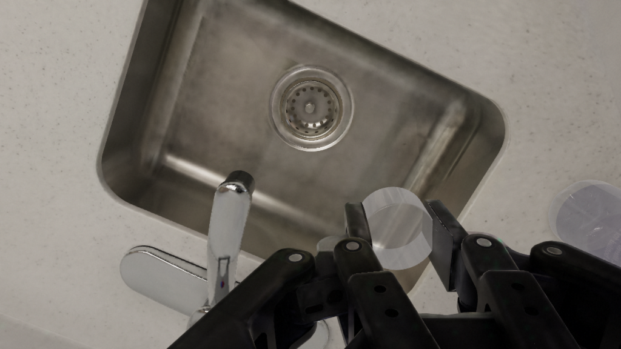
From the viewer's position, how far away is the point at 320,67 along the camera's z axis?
1.716ft

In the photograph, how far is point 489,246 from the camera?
122 mm

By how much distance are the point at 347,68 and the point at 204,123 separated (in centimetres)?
21.0

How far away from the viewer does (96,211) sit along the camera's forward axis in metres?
0.433

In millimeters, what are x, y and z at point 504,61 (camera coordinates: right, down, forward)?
(183, -107, 372)

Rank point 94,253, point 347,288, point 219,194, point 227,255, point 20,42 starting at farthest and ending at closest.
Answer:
point 94,253
point 20,42
point 227,255
point 219,194
point 347,288

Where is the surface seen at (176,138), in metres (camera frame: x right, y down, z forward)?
(-0.189, -0.051, 0.556)

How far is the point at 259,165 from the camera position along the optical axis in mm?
566

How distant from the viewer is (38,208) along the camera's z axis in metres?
0.435

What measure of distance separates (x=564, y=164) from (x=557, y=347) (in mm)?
390

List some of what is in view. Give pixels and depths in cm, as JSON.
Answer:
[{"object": "metal sink drain strainer", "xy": [308, 103], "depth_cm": 55.0}, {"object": "chrome tap", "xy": [232, 218], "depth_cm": 26.9}, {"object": "tap plate", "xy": [142, 262], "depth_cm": 43.9}]

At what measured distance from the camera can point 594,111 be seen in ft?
1.259

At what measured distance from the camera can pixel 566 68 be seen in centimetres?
37.2

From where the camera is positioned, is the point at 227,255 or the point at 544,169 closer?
the point at 227,255

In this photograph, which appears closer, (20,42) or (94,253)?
(20,42)

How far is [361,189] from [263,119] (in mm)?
173

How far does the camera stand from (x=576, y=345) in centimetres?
7.7

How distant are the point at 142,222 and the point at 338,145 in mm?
270
